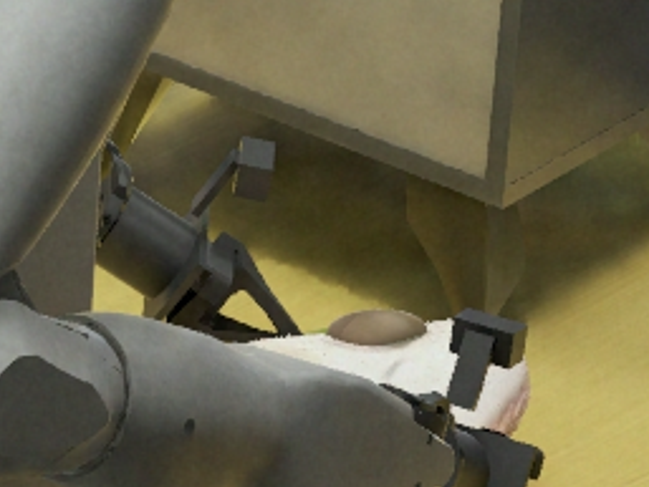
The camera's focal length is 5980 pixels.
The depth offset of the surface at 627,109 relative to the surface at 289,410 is 0.7 m.
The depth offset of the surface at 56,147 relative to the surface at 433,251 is -0.9 m.
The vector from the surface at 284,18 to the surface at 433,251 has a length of 0.2 m.
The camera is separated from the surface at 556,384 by 4.1 m.
